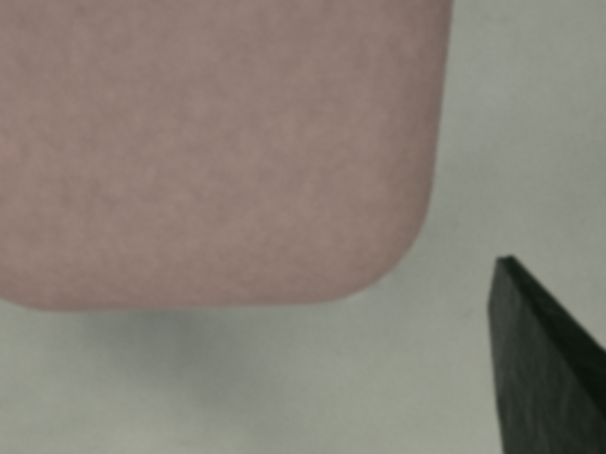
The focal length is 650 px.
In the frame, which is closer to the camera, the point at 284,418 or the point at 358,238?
the point at 358,238

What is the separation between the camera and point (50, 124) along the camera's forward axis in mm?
69

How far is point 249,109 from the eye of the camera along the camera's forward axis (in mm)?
70

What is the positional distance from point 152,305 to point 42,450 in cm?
25.7

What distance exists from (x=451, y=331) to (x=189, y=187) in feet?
0.763

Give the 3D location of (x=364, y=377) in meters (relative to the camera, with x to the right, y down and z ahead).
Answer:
(0.028, 0.069, 0.293)

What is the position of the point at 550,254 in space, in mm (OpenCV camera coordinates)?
(103, 12, 272)

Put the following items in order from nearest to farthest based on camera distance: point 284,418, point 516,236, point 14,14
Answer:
point 14,14 → point 516,236 → point 284,418

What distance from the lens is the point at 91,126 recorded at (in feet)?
0.227

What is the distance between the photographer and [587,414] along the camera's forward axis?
82 millimetres

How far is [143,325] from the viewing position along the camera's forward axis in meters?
0.273

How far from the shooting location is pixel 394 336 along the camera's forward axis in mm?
285

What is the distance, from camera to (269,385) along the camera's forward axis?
29.2 centimetres

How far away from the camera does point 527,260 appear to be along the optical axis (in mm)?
272

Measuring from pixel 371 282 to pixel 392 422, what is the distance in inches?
9.44

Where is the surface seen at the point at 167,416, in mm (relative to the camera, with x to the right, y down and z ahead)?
(-63, 89, 295)

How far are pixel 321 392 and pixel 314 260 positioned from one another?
0.228 metres

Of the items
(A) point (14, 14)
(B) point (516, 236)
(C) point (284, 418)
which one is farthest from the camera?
(C) point (284, 418)

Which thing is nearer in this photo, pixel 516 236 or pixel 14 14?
pixel 14 14

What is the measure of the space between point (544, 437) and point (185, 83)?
0.236 feet

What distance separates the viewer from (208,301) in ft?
0.277

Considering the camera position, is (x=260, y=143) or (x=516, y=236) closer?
(x=260, y=143)

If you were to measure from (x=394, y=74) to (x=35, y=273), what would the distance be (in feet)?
0.157
